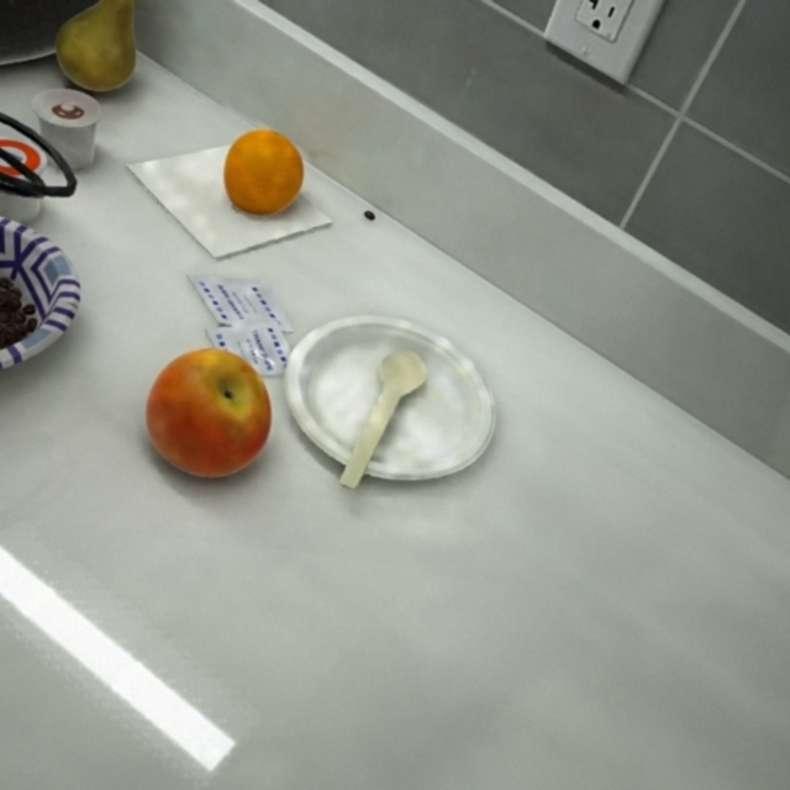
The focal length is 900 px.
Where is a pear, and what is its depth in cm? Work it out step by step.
Location: (101, 43)
Edges: (96, 4), (96, 91)
Apparent size = 91 − 4 = 87 px
Real size ≈ 7.0 cm
Depth = focal length × real size / apparent size = 900 × 7.0 / 87 = 72.4 cm
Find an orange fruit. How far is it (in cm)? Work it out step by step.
Location: (258, 163)
Edges: (263, 129), (263, 216)
Apparent size = 216 − 129 = 87 px
Real size ≈ 6.7 cm
Depth = focal length × real size / apparent size = 900 × 6.7 / 87 = 69.3 cm
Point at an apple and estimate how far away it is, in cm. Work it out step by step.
Location: (196, 400)
Edges: (208, 348), (208, 476)
Apparent size = 476 − 348 = 128 px
Real size ≈ 7.7 cm
Depth = focal length × real size / apparent size = 900 × 7.7 / 128 = 54.1 cm
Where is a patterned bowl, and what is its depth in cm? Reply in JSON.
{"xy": [43, 299], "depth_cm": 59.4}
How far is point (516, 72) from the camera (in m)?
0.680
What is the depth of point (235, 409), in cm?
53.4
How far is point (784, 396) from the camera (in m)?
0.682
